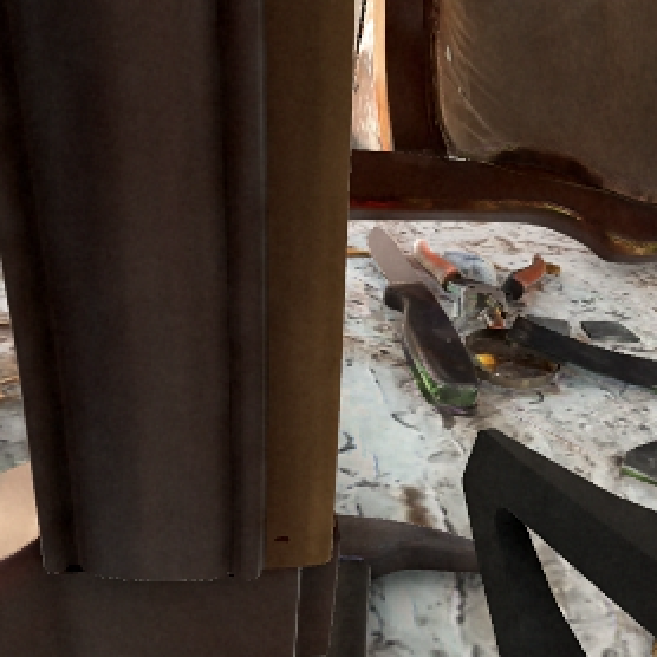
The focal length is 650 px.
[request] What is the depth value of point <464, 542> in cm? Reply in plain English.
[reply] Close to 26.7 centimetres.
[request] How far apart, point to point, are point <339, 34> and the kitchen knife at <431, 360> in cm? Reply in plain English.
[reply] Estimated: 32.0 centimetres.
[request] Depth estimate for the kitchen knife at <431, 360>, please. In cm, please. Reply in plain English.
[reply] It's 40.0 centimetres away.
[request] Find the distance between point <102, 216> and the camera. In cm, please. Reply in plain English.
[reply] Its depth is about 10.0 centimetres.
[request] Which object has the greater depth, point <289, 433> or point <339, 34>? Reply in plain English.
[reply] Point <289, 433> is further.
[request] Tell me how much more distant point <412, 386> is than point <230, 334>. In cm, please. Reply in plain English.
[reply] Around 28.4 centimetres deeper.
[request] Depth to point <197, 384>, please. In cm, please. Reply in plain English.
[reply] It's roughly 11.8 centimetres from the lens.
